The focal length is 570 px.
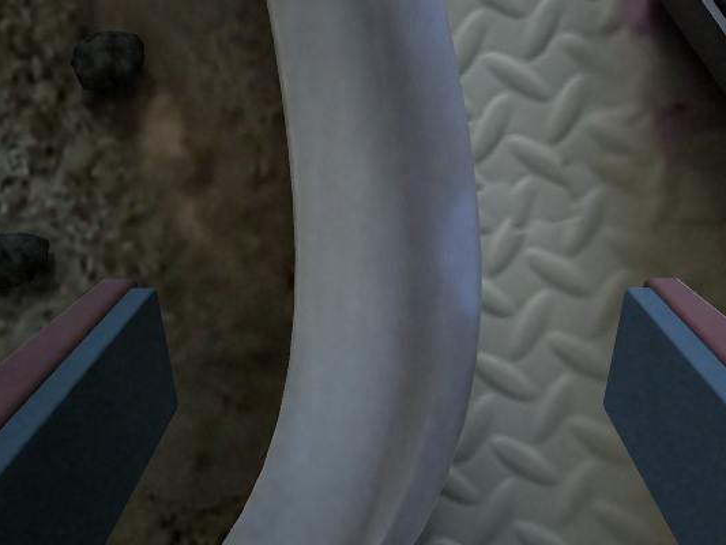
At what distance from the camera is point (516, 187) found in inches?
8.57

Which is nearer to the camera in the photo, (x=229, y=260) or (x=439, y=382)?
(x=439, y=382)

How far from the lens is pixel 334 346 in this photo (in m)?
0.091

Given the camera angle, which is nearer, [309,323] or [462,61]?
[309,323]

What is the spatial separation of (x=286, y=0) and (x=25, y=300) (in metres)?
0.160

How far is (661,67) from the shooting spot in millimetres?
215

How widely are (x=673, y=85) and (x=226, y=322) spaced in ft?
0.630

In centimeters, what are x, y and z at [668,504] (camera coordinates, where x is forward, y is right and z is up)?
(6.2, 3.4, -2.6)

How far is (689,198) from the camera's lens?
0.214 metres

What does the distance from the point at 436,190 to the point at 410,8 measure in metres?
0.040

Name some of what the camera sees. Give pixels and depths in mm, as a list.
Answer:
- grey litter scoop (699, 22): 198 mm

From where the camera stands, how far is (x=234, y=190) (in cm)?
21.1

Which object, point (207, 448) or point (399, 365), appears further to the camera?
point (207, 448)

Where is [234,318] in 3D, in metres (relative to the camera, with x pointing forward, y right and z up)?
(0.209, -0.046, -0.017)

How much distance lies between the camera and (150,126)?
0.215 metres

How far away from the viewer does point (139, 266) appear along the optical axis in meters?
0.212

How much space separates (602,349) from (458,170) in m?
0.125

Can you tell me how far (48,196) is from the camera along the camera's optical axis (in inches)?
8.24
